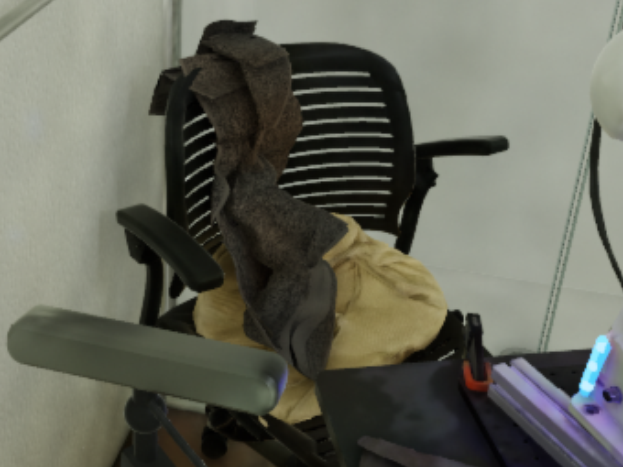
(1) depth of the grey brown towel at pixel (228, 52)
Answer in a sentence.
Solution: It's about 155 centimeters away.
(2) distance from camera to pixel (96, 231)? Tell me briefly.
Solution: About 158 centimeters.
(3) At what distance from the camera does the black chair at pixel (413, 176) appear? Tell me briefly.
Solution: 174 centimeters or so.
(4) How far back from the lens is pixel (74, 321)? Tell me briefly.
Solution: About 63 centimeters from the camera.
